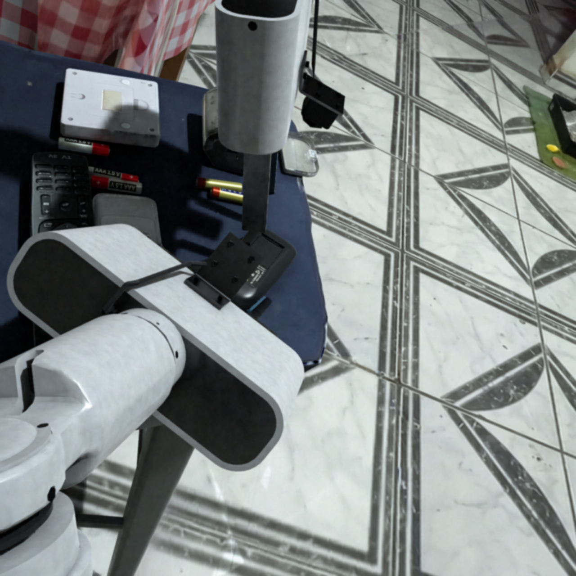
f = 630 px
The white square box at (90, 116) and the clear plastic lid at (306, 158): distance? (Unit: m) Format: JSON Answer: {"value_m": 0.223}
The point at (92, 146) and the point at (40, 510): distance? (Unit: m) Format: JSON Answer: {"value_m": 0.422}
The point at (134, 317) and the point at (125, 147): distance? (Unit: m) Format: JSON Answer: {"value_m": 0.335}
